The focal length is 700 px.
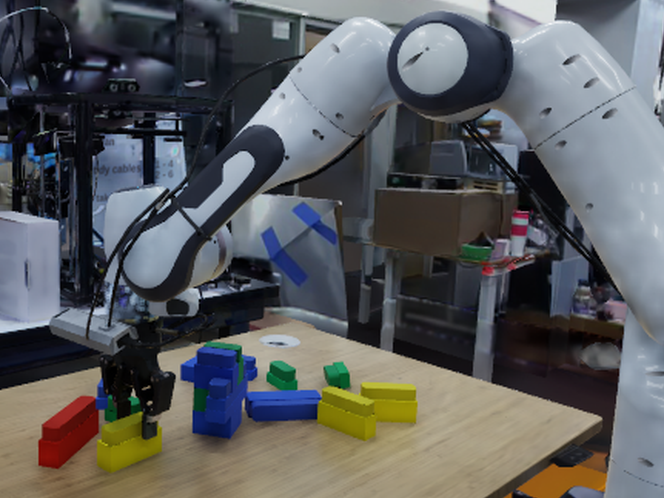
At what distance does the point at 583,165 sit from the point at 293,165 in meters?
0.301

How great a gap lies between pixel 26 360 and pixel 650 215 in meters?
1.179

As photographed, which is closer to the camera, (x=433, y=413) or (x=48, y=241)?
(x=433, y=413)

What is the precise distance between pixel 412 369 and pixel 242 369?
477 mm

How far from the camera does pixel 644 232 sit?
67.6cm

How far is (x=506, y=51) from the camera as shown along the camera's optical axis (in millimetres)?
704

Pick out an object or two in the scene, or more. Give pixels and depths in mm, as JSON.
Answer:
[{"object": "red block", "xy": [74, 417], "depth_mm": 981}, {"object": "yellow block", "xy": [130, 443], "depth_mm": 965}, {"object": "white box", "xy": [34, 287], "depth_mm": 1384}]

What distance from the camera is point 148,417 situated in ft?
3.155

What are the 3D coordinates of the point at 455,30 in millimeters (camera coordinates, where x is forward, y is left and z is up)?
(688, -116, 209)

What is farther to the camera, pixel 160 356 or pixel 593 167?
pixel 160 356

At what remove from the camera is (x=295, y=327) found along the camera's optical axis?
68.11 inches

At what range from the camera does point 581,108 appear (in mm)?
703

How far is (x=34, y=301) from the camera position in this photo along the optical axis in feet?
4.554

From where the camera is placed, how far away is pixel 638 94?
2.358ft

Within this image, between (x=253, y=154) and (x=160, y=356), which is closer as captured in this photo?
(x=253, y=154)

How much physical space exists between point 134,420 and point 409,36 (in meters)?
0.643

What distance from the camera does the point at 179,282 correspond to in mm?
812

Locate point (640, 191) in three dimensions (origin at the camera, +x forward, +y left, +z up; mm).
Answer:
(689, -283, 53)
